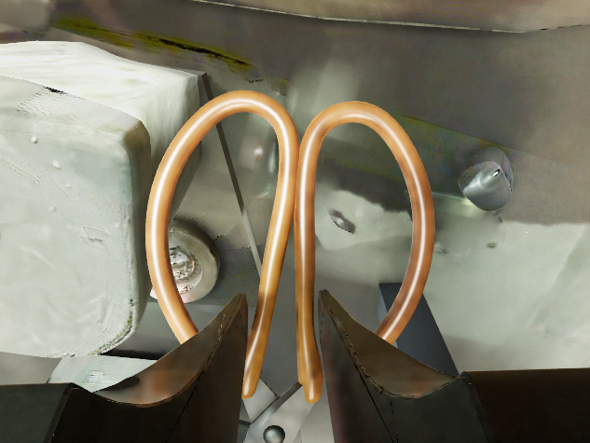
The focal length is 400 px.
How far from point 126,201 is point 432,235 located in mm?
127

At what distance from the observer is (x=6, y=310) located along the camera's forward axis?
0.658ft

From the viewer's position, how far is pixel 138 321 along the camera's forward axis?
0.685 ft

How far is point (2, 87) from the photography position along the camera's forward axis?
0.182 metres

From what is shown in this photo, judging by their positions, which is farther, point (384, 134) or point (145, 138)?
point (145, 138)

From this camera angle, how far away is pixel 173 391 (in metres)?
0.068

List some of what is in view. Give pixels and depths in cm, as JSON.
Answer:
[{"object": "orange handled scissors", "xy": [268, 423], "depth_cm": 15.0}]

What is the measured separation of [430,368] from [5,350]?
22.7cm

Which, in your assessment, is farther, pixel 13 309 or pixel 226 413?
pixel 13 309

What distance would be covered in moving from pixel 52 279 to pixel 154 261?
0.083 m

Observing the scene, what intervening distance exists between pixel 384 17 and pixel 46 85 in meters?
0.302

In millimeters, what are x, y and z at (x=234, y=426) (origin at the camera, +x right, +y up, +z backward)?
(-18, -60, -119)

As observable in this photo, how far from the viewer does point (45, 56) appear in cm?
27.0

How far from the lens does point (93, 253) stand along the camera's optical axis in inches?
7.30

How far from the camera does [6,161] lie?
6.51 inches

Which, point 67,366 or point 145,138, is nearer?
point 145,138

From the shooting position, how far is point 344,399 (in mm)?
99

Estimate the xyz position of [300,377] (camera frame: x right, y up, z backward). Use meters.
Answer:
(0.002, -0.057, -0.149)
